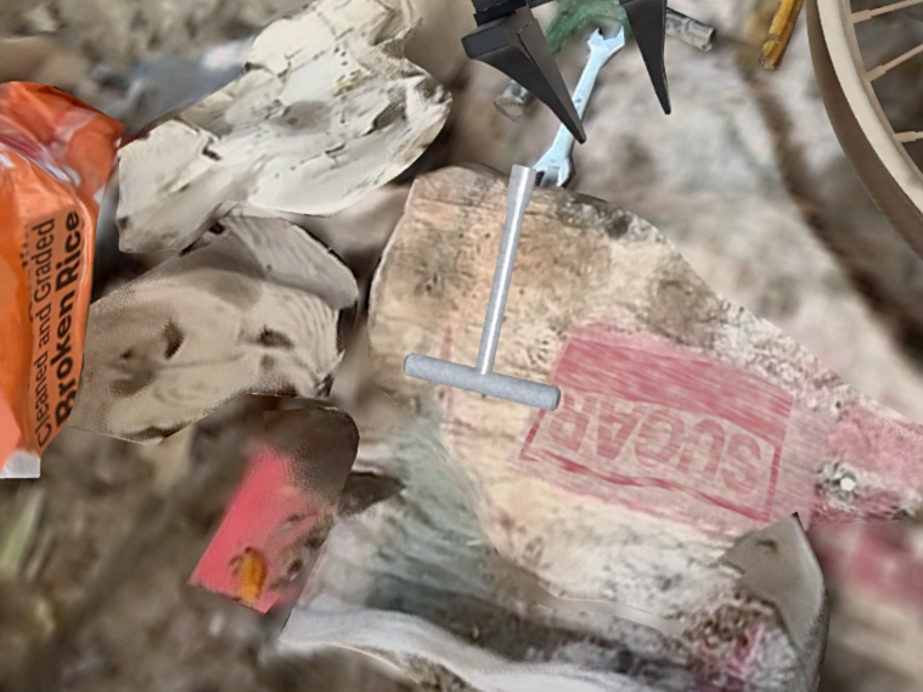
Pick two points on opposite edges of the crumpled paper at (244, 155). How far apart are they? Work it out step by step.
True size: about 24.3 cm
Edges: (119, 235), (403, 56)
Apparent size = sqrt((403 - 119)^2 + (235 - 56)^2) = 336 px
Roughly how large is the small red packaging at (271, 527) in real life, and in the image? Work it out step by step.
True size: about 14.2 cm
Edges: (237, 604), (325, 407)
Apparent size = sqrt((325 - 237)^2 + (604 - 407)^2) = 216 px
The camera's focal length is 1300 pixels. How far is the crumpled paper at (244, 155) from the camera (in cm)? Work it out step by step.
Depth = focal length * true size / apparent size = 1300 * 24.3 / 336 = 94.0 cm
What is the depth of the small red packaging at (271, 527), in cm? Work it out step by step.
Depth = focal length * true size / apparent size = 1300 * 14.2 / 216 = 85.5 cm
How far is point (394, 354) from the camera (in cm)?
82.9
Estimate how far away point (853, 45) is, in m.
0.733
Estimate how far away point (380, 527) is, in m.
0.833
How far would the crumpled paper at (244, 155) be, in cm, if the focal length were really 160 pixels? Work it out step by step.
Depth = focal length * true size / apparent size = 160 * 24.3 / 336 = 11.6 cm
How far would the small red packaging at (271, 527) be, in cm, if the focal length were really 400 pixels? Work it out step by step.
Depth = focal length * true size / apparent size = 400 * 14.2 / 216 = 26.3 cm
